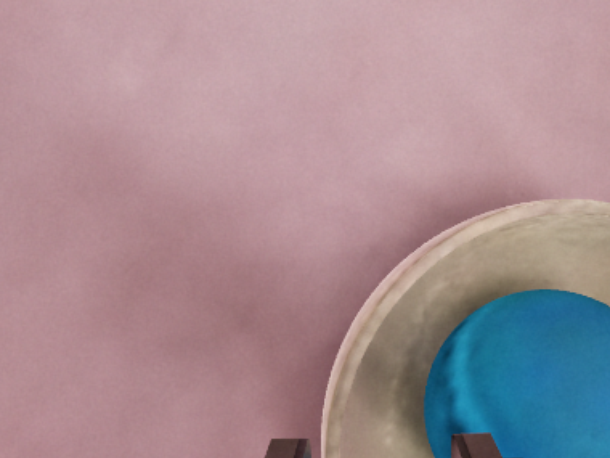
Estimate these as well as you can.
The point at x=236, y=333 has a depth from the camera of 24.2 centimeters.
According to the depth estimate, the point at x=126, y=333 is 23.6 centimeters from the camera.
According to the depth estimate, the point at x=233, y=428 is 24.4 centimeters from the camera.
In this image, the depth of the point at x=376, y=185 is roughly 24.6 centimeters.
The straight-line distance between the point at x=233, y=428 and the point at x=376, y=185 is 8.2 centimeters.
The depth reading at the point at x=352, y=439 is 22.4 centimeters.
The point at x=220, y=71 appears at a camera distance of 23.4 centimeters.
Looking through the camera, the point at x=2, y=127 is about 22.5 centimeters away.
